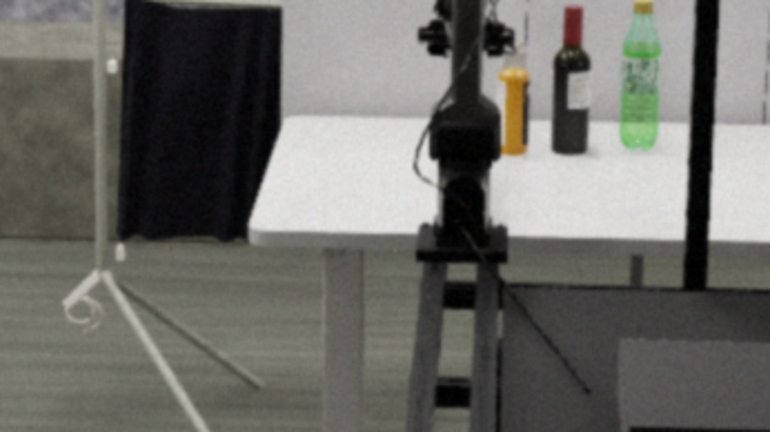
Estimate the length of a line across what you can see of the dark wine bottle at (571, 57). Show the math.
Real size ≈ 24.1 cm
Endpoints: (571, 4), (571, 155)
Apparent size = 155 - 4 = 151 px
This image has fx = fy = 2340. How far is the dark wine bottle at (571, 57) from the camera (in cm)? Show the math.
Distance = focal length · real size / apparent size = 2340 · 24.1 / 151 = 373.5 cm
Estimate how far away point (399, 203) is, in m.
3.459
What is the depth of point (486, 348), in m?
2.878
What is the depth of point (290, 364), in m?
4.846
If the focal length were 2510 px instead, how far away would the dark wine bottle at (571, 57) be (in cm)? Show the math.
Distance = focal length · real size / apparent size = 2510 · 24.1 / 151 = 400.6 cm
